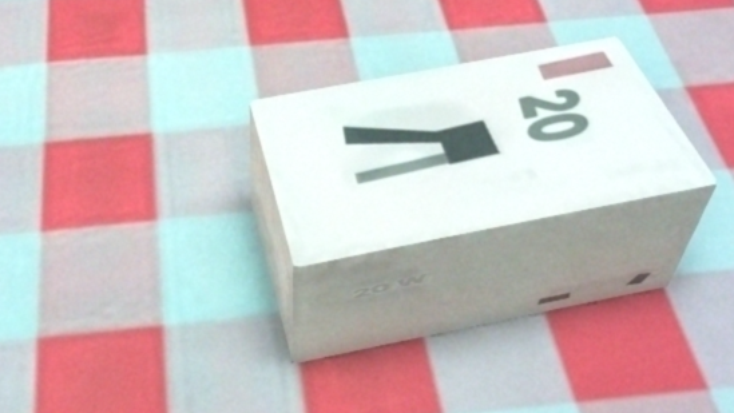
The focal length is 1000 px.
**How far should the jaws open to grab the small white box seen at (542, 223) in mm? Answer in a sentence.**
Width-wise, the small white box seen at (542, 223) comes in at 80 mm.

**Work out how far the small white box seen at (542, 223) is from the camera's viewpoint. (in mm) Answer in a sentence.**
Relative to the camera, the small white box seen at (542, 223) sits at a depth of 277 mm.

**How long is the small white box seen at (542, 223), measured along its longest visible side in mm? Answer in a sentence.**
Along its longest axis, the small white box seen at (542, 223) measures 128 mm.

